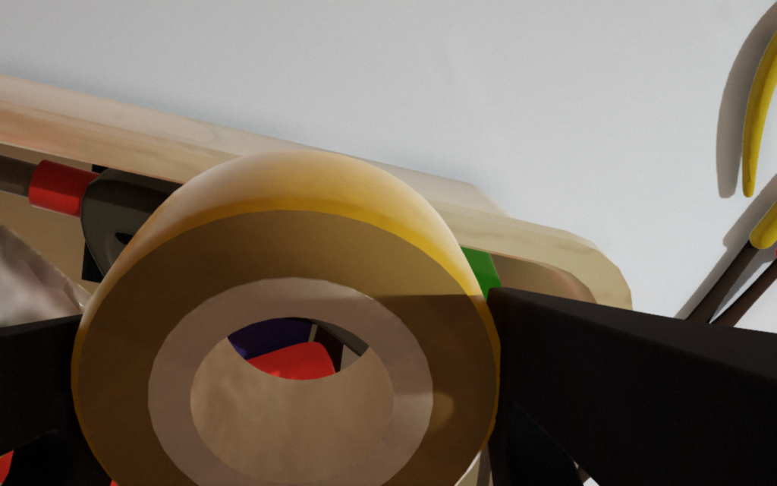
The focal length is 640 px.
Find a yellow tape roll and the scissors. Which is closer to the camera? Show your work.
Yellow tape roll: at (373, 276), depth ≈ 5.9 cm
Scissors: at (767, 61), depth ≈ 20.0 cm
Compare the depths: 5.9 < 20.0
Closer to the camera: yellow tape roll
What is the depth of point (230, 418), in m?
0.07
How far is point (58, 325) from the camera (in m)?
0.06
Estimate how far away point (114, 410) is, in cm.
6.2
